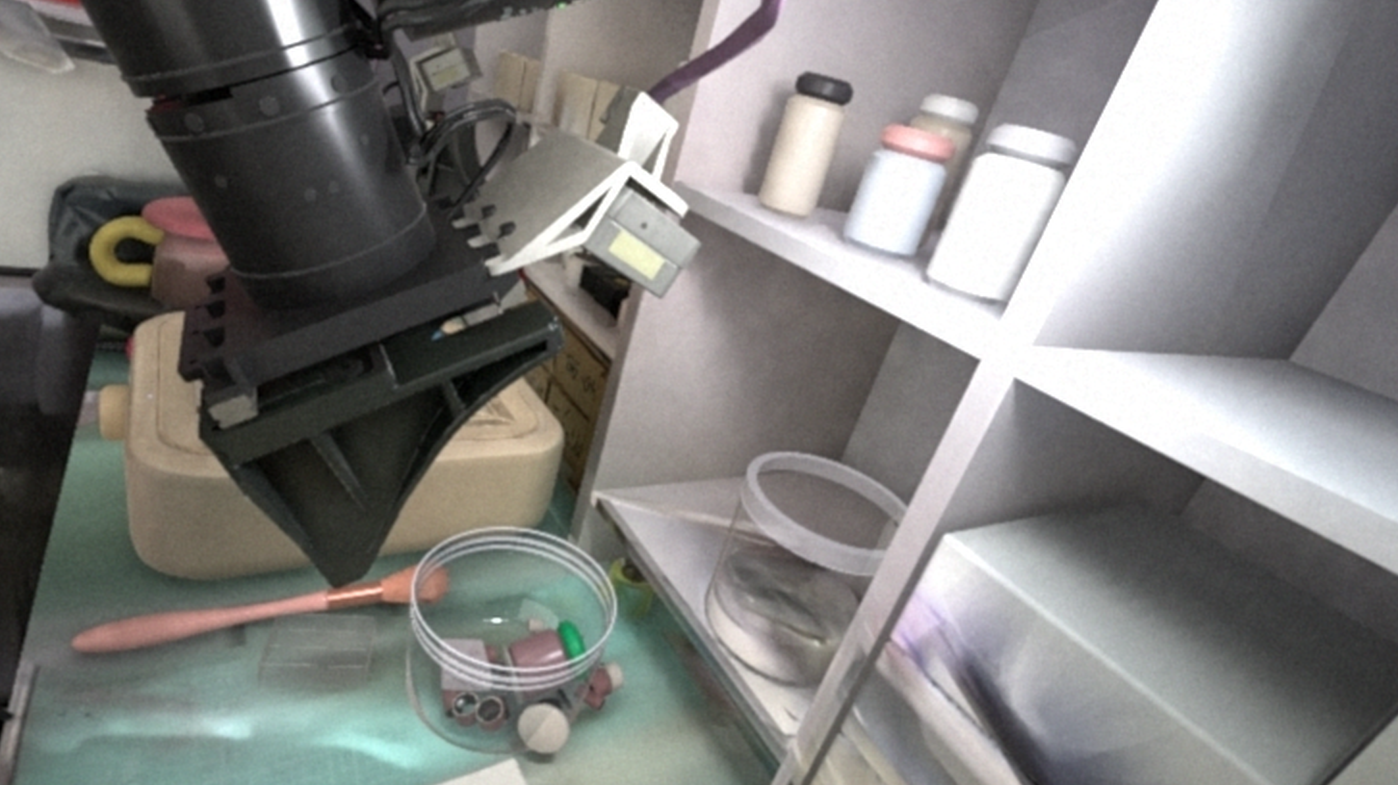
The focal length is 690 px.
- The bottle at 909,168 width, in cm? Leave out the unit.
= 3.5
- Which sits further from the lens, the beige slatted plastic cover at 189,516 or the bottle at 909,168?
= beige slatted plastic cover
